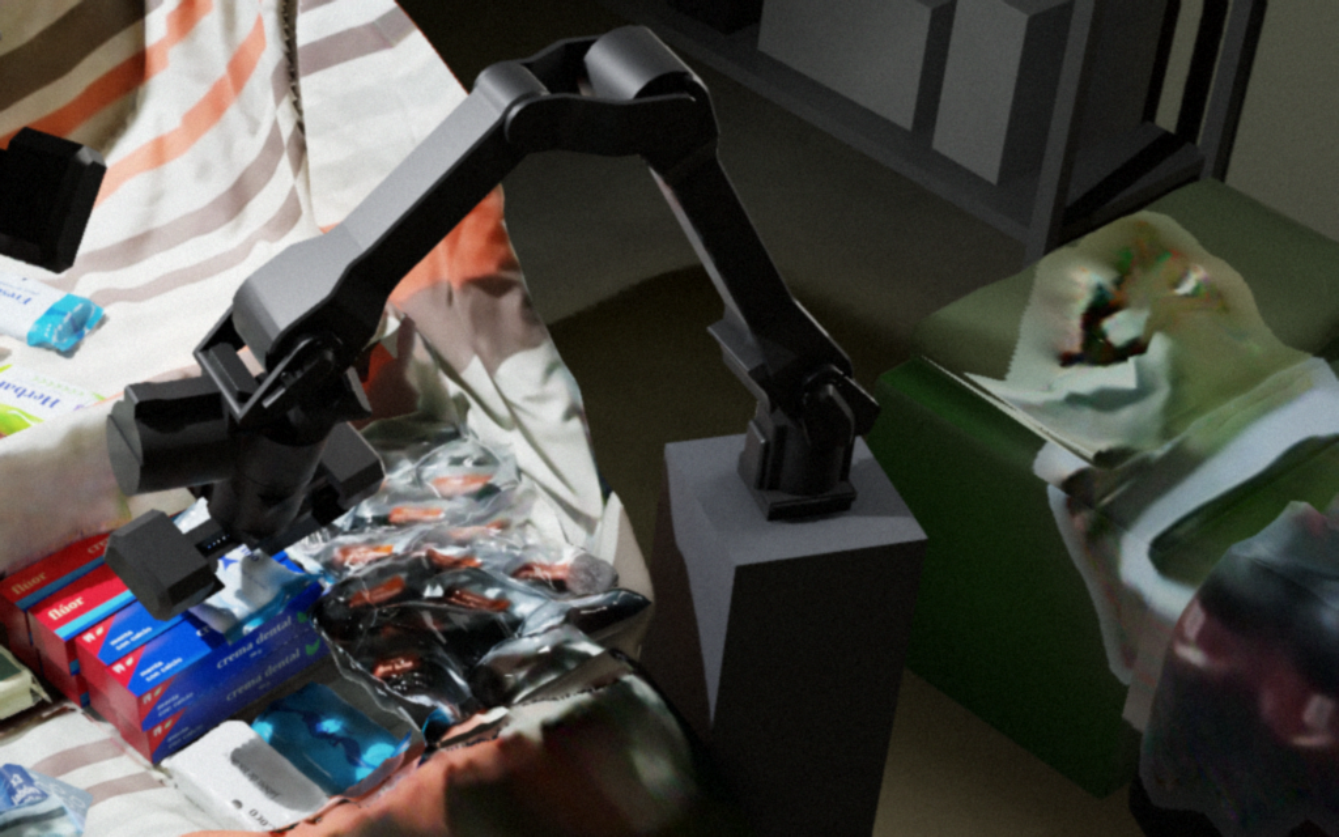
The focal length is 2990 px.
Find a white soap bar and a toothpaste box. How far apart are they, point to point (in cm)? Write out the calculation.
White soap bar: pixel (215, 773), depth ≈ 190.1 cm
Toothpaste box: pixel (242, 691), depth ≈ 197.2 cm
Difference in the image plane ≈ 4.6 cm
Depth difference = 197.2 − 190.1 = 7.1 cm
Total distance = √(difference in the image plane² + depth difference²) = √(4.6² + 7.1²) = 8.5 cm
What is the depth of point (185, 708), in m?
1.94
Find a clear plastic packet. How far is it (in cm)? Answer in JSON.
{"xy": [471, 468], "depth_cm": 209.1}
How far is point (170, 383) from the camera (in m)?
1.75
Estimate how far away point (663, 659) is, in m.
2.14
